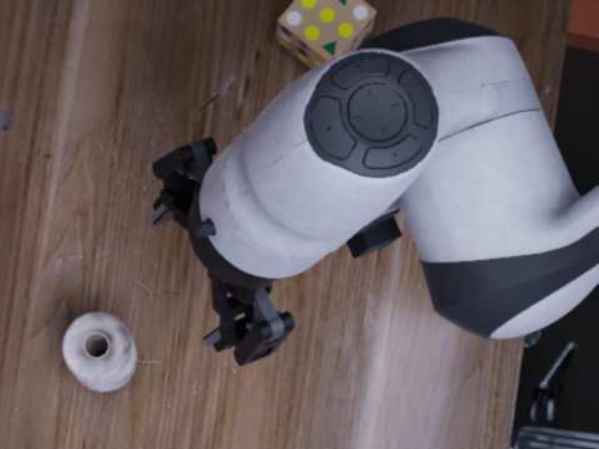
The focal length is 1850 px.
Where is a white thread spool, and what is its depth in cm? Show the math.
Position in the image: (85, 345)
Edges: (71, 371), (129, 332)
Size in pixels = √((129 − 71)² + (371 − 332)²) = 70 px
Actual size ≈ 5.2 cm
Distance from the camera = focal length × actual size ÷ size in pixels = 1850 × 5.2 ÷ 70 = 137.4 cm
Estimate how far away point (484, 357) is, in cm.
147.8
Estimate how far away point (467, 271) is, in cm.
102.2
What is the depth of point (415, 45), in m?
1.033
